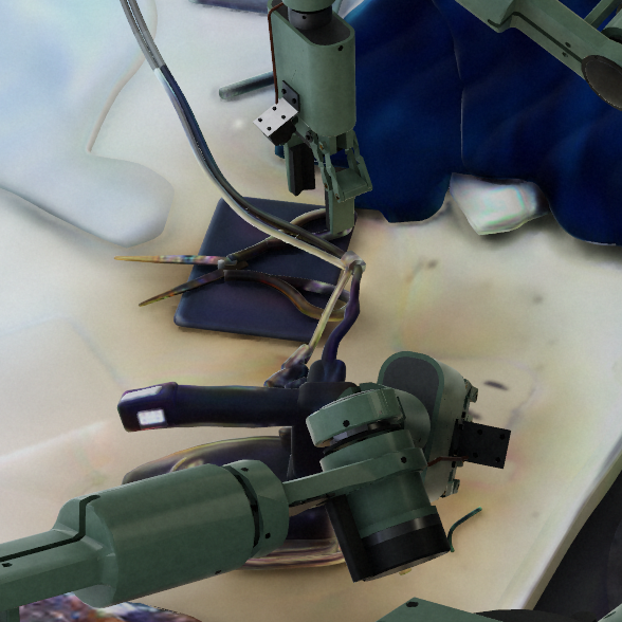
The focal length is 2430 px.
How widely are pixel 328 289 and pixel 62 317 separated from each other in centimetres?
23.3

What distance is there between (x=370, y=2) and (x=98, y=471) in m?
0.764

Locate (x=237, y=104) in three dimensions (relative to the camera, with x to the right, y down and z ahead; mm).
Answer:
(-72, -204, 2397)

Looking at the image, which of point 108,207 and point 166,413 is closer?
point 166,413

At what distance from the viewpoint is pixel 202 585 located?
1.857 meters

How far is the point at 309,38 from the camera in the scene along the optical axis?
2.045m

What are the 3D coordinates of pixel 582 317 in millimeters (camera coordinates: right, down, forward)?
(237, 6, 2122)

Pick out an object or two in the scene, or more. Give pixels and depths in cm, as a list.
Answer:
- small white crumpled cloth (514, 206): 222.8 cm
- long thin cable (187, 124): 209.2 cm
- dark tablet (236, 303): 212.6 cm
- scissors (227, 266): 215.9 cm
- dark grey rod (242, 87): 240.5 cm

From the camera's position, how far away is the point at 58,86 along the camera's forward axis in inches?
94.49

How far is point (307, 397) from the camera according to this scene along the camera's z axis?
1823 millimetres

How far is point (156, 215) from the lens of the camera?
87.97 inches

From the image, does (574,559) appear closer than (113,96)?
Yes

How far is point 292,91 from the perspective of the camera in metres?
2.097

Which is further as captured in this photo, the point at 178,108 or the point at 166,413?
the point at 178,108

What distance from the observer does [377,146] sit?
91.15 inches

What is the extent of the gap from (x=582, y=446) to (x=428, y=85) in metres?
0.540

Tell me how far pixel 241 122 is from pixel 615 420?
554 millimetres

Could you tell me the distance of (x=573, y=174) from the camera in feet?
7.401
